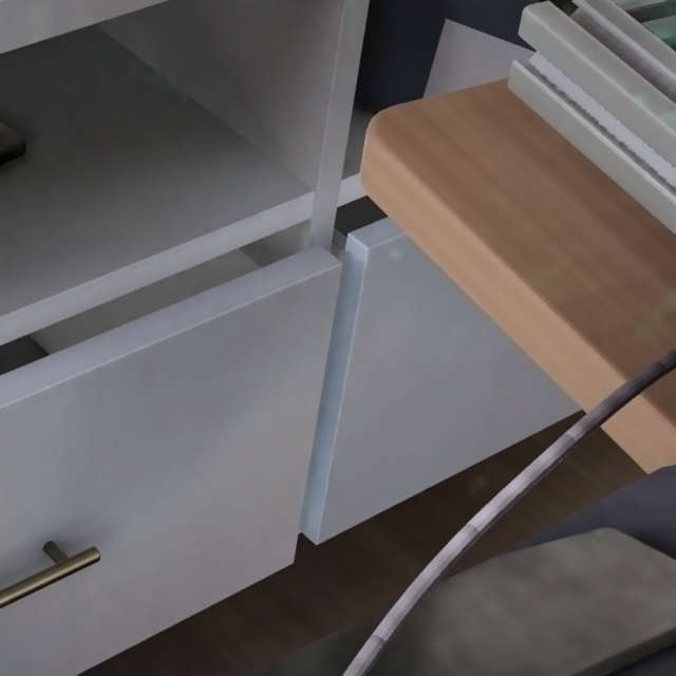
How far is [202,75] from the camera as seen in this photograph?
4.634 feet

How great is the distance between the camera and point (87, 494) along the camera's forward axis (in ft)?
4.322

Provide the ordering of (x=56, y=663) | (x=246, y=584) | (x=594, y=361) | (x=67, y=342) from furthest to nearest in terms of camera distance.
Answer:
(x=67, y=342) > (x=246, y=584) > (x=56, y=663) > (x=594, y=361)

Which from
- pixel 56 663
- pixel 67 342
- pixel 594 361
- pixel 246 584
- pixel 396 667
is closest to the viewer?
pixel 396 667

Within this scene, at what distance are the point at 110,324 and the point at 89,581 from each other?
0.244 meters

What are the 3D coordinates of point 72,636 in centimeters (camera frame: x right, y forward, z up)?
(-16.5, 138.9, -18.5)

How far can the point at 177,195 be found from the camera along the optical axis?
134.3cm

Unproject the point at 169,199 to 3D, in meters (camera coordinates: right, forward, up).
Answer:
(-0.101, 1.339, 0.083)

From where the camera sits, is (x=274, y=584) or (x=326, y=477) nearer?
(x=326, y=477)

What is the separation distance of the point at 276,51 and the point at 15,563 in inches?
13.46

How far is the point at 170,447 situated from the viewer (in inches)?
53.08

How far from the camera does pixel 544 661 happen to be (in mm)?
628

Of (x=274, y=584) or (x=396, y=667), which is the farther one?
(x=274, y=584)

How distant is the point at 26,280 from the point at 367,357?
27.2cm

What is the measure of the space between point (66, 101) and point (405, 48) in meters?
0.215

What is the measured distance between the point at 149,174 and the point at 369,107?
0.558ft

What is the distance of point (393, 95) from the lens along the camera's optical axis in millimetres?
1427

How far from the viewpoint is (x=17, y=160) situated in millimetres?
1351

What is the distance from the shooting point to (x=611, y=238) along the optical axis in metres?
0.813

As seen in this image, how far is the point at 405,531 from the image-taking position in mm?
1732

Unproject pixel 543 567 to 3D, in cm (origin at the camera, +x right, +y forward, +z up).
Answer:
(6.0, 65.8, -6.8)

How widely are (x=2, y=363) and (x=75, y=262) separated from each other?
35.6 centimetres

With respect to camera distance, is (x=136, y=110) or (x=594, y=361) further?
(x=136, y=110)
